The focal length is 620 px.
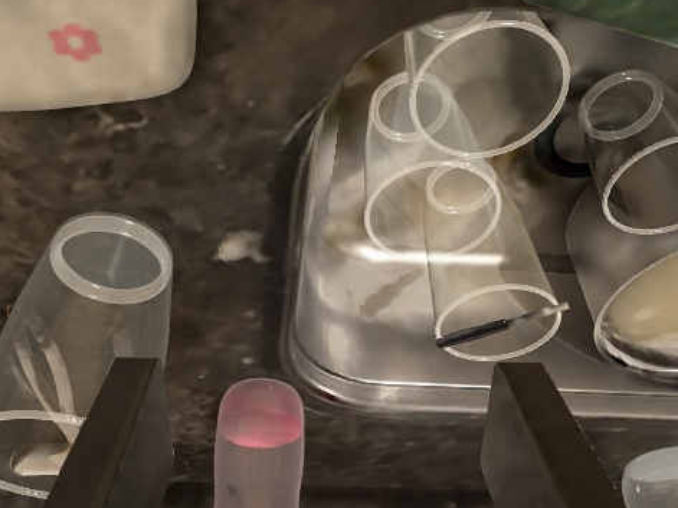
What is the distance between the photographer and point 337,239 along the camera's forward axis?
549 mm

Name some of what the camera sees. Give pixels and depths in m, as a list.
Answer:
- pink bottle [255, 494]: 0.388 m
- clear glass [655, 154]: 0.465 m
- knife [487, 331]: 0.410 m

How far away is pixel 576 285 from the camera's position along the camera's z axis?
0.58 meters

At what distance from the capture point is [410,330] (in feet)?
1.73

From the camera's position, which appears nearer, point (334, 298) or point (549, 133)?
point (549, 133)

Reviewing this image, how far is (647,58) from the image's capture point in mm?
443

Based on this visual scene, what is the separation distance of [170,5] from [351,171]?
0.913 ft

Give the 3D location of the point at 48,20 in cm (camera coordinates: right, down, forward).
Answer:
(-11.5, -9.2, 24.0)

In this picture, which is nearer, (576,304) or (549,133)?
(549,133)

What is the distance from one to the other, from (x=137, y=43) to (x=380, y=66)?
0.733ft

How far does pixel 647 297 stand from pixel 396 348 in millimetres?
195

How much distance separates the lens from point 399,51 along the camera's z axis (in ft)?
1.41

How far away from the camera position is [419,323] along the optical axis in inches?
21.01

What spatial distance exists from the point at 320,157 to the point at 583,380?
280mm

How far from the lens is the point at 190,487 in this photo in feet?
1.86

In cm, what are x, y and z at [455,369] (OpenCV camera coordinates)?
(9.4, 9.3, 51.0)

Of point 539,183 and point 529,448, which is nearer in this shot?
point 529,448

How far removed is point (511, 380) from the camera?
90 mm
